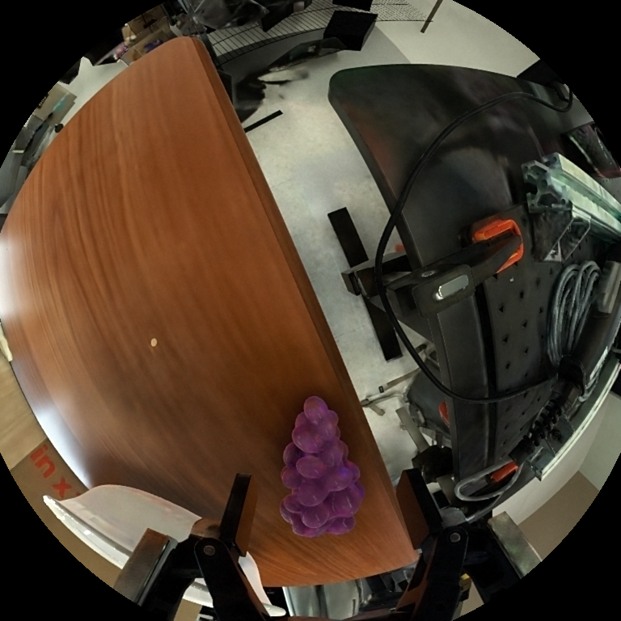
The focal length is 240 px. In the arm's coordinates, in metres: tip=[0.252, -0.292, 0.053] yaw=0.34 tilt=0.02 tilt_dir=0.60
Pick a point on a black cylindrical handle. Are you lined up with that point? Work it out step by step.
Black cylindrical handle: pixel (570, 363)
Spot straight below the gripper: (327, 470)
Error right in the image ≈ 0.196 m
Error up in the image ≈ 0.039 m
Image right, in the arm's axes = (cos(yaw), sin(yaw)) = (cos(0.34), sin(0.34)) = (0.943, 0.333)
Image up, in the arm's axes = (-sin(yaw), cos(yaw)) = (-0.333, 0.943)
Move = error right × image right + error up × image up = 0.196 × (0.943, 0.333) + 0.039 × (-0.333, 0.943) = (0.172, 0.102) m
Goal = tip + move = (0.252, -0.292) + (0.172, 0.102) = (0.424, -0.190) m
Distance to move = √(0.172² + 0.102²) = 0.200 m
Lined up (within 0.02 m)? 0.200 ≥ 0.02, so no
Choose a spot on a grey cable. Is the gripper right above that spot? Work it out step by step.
Grey cable: pixel (463, 483)
Spot straight below the gripper: (327, 470)
Error right in the image ≈ 0.133 m
Error up in the image ≈ -0.085 m
Image right, in the arm's axes = (cos(yaw), sin(yaw)) = (cos(0.34), sin(0.34)) = (0.943, 0.333)
Image up, in the arm's axes = (-sin(yaw), cos(yaw)) = (-0.333, 0.943)
Move = error right × image right + error up × image up = 0.133 × (0.943, 0.333) + (-0.085) × (-0.333, 0.943) = (0.154, -0.036) m
Goal = tip + move = (0.252, -0.292) + (0.154, -0.036) = (0.406, -0.328) m
Distance to move = √(0.154² + (-0.036)²) = 0.158 m
Lined up (within 0.02 m)? 0.158 ≥ 0.02, so no
